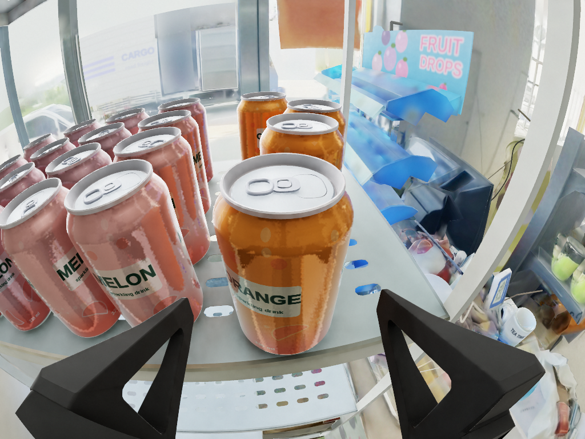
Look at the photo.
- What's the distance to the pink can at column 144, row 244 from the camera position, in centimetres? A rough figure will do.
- 11 centimetres
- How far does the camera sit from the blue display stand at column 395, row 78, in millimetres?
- 540 millimetres
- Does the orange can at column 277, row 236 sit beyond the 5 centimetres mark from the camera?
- Yes
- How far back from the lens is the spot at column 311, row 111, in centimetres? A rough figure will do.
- 21 centimetres
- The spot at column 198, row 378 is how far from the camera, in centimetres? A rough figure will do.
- 15 centimetres
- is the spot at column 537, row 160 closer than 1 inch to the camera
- No
